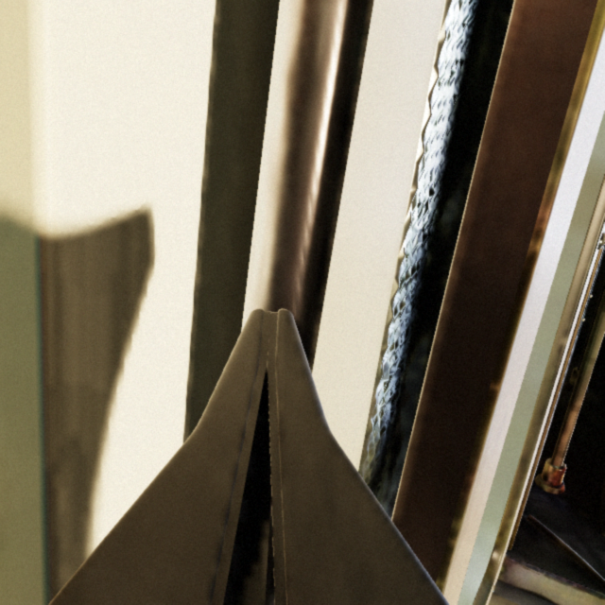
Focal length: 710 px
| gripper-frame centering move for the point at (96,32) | left by 26mm, up by 42mm |
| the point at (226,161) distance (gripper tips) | 55mm |
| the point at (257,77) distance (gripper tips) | 69mm |
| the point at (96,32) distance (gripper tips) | 53mm |
